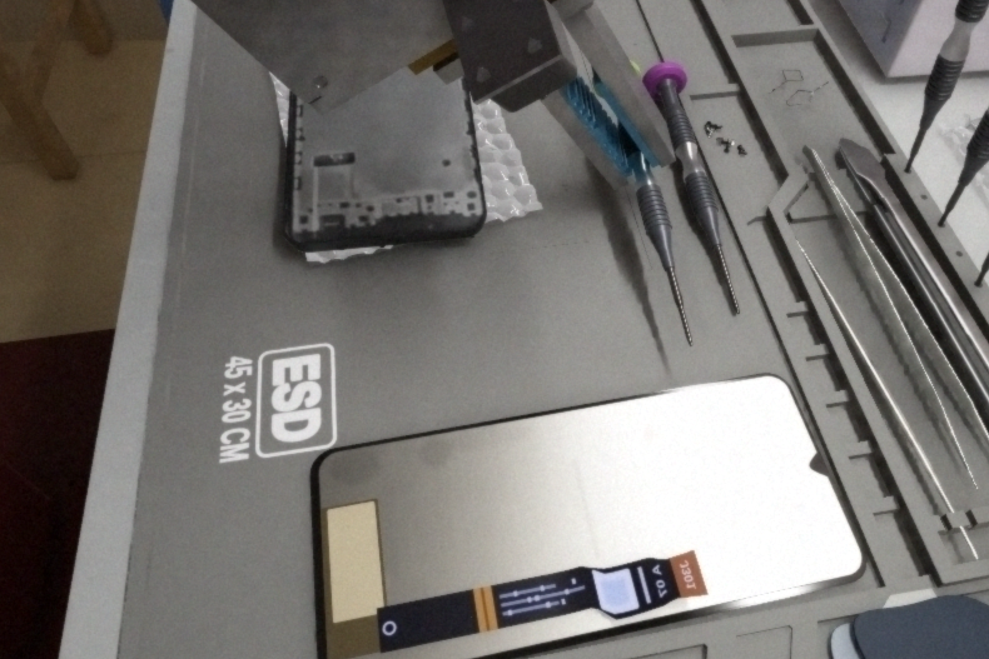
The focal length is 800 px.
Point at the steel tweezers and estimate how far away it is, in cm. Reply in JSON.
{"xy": [853, 230], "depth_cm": 30.5}
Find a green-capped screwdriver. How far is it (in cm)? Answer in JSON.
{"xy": [647, 209], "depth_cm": 28.7}
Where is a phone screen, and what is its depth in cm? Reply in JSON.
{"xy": [682, 545], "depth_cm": 23.7}
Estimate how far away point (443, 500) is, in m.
0.242
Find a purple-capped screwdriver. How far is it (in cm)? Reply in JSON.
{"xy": [667, 86], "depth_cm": 34.4}
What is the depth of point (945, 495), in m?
0.246
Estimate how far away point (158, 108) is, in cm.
34.5
